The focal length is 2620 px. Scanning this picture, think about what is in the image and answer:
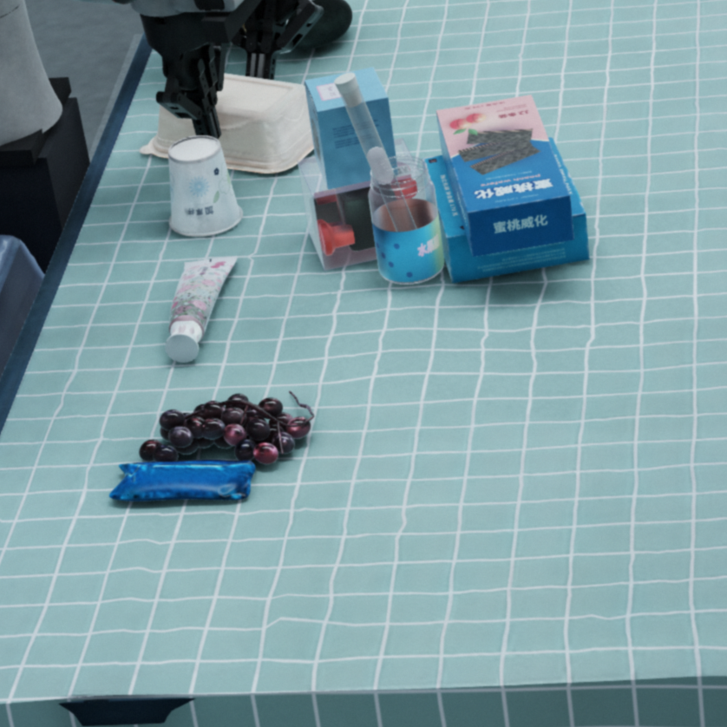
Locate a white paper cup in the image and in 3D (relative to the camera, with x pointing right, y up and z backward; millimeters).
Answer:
(190,199), at (-173, 164, -2610)

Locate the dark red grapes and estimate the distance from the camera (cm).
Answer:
[239, 413], 228.6 cm

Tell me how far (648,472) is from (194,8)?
2.347ft

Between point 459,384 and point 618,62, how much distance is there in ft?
2.06

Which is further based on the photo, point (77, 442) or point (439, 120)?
point (439, 120)

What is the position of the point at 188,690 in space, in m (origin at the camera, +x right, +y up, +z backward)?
(-0.135, -0.253, -2.027)

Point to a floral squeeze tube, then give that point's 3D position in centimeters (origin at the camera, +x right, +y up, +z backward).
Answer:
(194, 289), at (-16.0, 7.0, -248.7)

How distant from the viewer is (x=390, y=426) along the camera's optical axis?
2303 millimetres

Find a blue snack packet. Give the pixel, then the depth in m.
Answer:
[141, 481], 2.250 m

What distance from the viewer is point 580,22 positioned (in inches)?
115.37

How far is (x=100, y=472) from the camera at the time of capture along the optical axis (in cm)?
229.6

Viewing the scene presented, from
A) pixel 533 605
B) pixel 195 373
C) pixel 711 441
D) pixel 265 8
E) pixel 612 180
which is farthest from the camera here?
pixel 265 8

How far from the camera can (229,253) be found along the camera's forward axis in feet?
8.51

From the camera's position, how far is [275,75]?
2.92 meters

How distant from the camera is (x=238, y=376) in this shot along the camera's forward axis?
2401 millimetres

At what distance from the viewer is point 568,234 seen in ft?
7.95

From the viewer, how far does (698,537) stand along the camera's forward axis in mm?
2106

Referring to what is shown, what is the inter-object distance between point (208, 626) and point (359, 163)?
0.58 meters

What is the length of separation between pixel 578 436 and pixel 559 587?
21.0 centimetres

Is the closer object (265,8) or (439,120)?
(439,120)

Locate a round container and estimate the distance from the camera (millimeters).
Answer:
(392, 208), 2450 millimeters

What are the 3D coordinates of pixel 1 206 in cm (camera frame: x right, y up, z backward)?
(-39.7, 17.2, -286.6)
